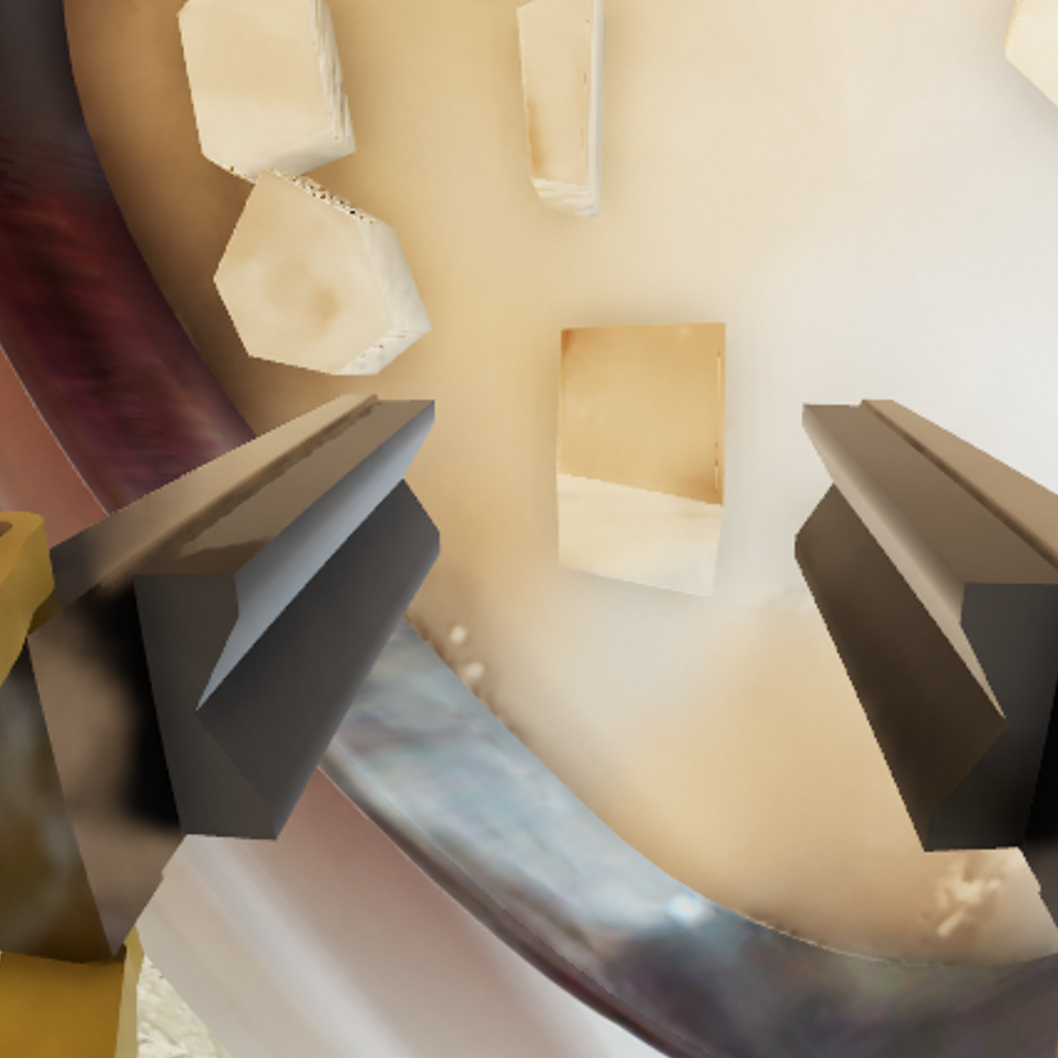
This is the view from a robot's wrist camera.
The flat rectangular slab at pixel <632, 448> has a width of 2.8 cm.
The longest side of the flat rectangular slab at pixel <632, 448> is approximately 4.7 cm.
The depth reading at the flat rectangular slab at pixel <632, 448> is 16.9 cm.
